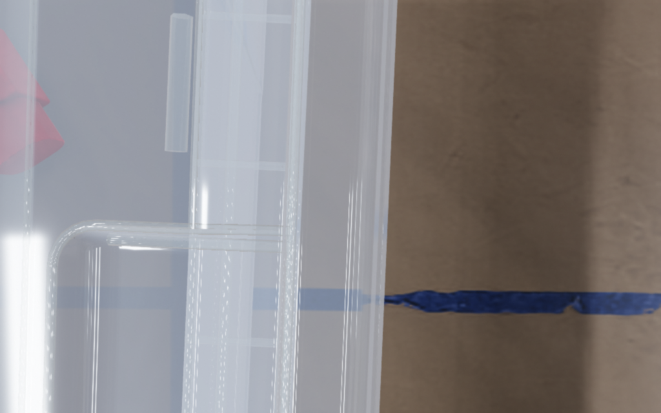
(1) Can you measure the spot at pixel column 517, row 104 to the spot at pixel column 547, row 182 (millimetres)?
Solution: 38mm.
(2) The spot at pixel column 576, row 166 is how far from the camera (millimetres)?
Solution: 275mm.
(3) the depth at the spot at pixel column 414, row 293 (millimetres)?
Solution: 277mm.
